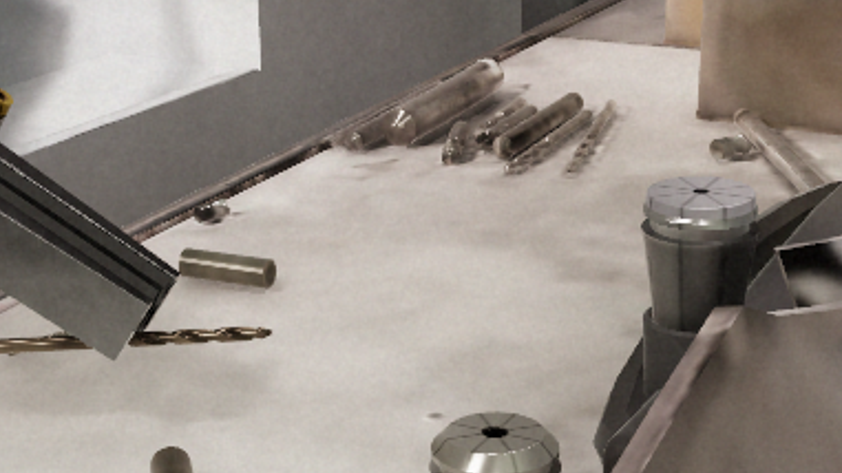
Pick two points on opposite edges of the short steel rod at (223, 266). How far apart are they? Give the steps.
Actual span ≈ 3.6 cm
Endpoints: (179, 261), (276, 274)
Apparent span = √((276 - 179)² + (274 - 261)²) = 98 px
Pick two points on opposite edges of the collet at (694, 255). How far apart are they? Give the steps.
Actual span ≈ 2.8 cm
Endpoints: (645, 255), (753, 255)
Apparent span = 753 - 645 = 108 px
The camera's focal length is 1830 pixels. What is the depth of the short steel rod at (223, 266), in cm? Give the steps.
Depth = focal length · actual span / apparent span = 1830 · 3.6 / 98 = 67.2 cm
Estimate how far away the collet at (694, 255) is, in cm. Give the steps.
Depth = focal length · actual span / apparent span = 1830 · 2.8 / 108 = 47.4 cm
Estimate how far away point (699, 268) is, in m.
0.47
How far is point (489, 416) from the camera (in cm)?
44.8
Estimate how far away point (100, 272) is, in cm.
51.2
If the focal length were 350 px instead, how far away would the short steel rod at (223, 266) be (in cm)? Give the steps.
Depth = focal length · actual span / apparent span = 350 · 3.6 / 98 = 12.9 cm
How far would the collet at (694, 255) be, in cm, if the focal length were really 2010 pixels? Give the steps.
Depth = focal length · actual span / apparent span = 2010 · 2.8 / 108 = 52.1 cm
